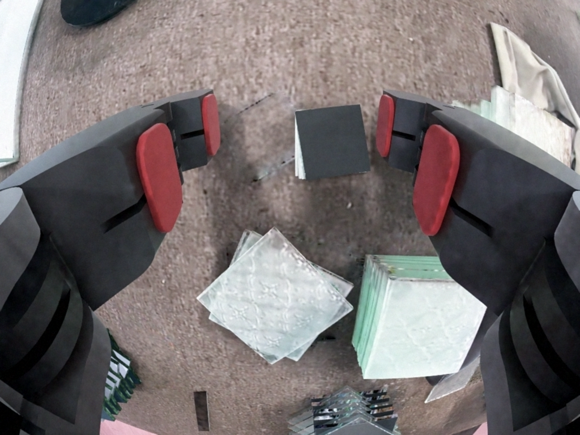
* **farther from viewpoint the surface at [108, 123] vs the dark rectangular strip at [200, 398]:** the dark rectangular strip at [200, 398]
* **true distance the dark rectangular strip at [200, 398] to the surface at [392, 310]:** 251mm
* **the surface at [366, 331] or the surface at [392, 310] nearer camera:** the surface at [392, 310]
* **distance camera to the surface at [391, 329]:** 160mm
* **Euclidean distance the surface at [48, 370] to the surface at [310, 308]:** 184mm
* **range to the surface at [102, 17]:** 159mm
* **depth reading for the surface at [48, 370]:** 26mm
